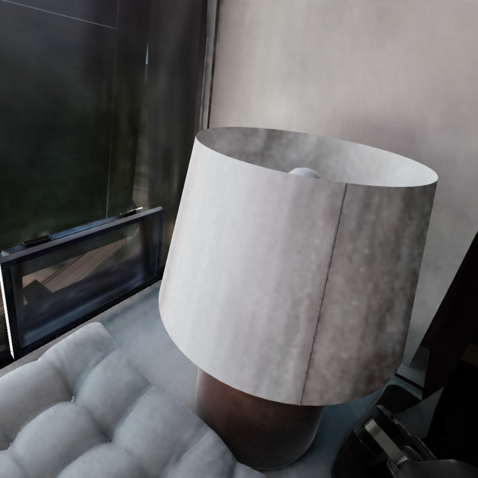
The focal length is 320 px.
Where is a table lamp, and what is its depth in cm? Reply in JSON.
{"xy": [339, 282], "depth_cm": 21.6}
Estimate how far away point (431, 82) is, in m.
0.398
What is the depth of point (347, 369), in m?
0.238
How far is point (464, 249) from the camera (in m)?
0.426
